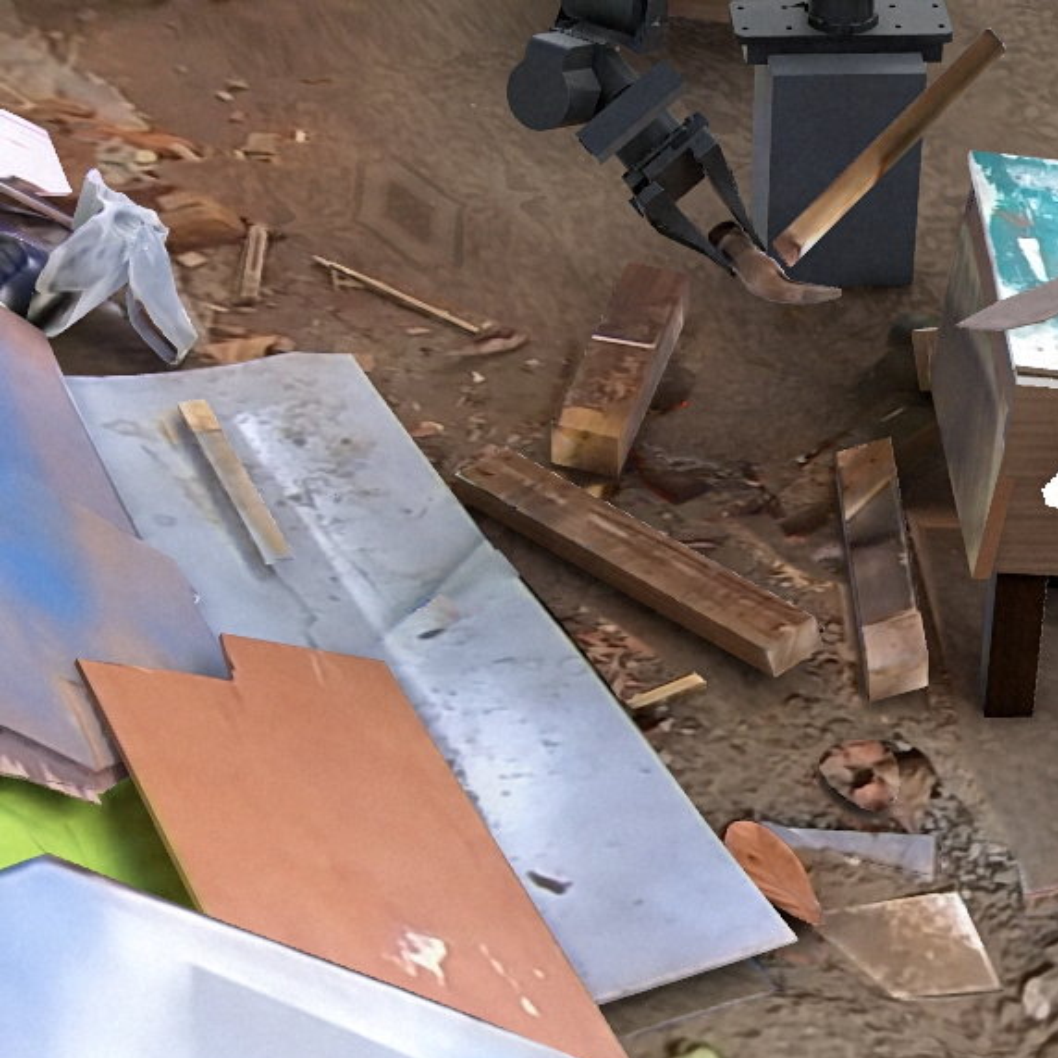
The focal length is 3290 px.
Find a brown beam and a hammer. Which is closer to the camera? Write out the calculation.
Brown beam: pixel (637, 328), depth ≈ 293.7 cm
Hammer: pixel (862, 182), depth ≈ 264.7 cm
Compare the depths: 264.7 < 293.7
Answer: hammer
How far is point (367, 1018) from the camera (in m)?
1.944
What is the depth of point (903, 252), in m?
3.091
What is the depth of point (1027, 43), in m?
3.527
